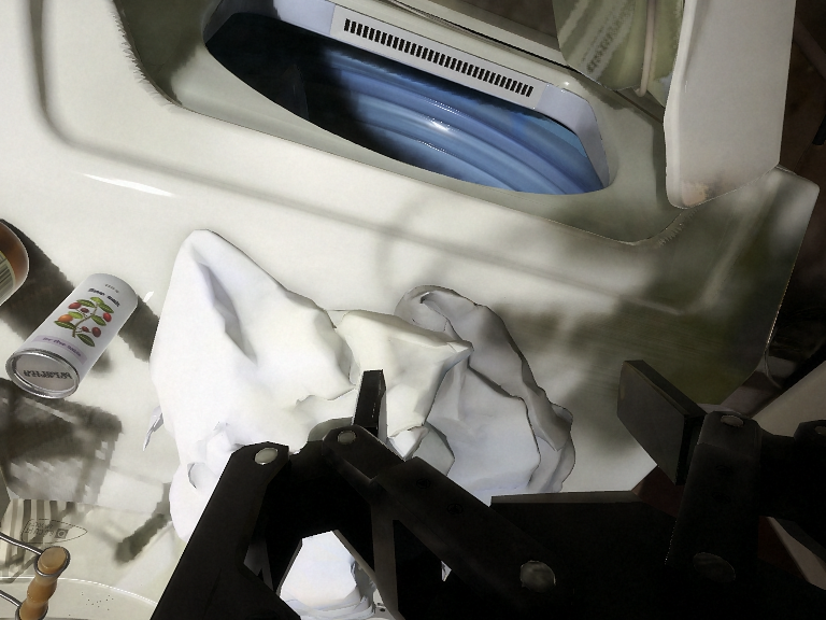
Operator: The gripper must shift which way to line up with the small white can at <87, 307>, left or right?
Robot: left
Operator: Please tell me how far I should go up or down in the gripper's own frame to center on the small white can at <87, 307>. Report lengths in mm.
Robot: down by 24 millimetres
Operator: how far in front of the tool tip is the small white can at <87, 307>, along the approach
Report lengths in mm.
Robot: about 166 millimetres
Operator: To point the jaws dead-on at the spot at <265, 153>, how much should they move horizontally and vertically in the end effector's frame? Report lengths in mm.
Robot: left by 134 millimetres / up by 78 millimetres
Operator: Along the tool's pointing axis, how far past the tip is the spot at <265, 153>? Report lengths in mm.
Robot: about 214 millimetres
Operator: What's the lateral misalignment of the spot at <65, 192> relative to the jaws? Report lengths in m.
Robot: left by 0.26 metres
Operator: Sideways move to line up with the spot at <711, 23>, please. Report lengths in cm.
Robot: right by 16 centimetres
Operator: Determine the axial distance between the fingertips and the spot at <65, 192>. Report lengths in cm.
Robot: about 18 centimetres
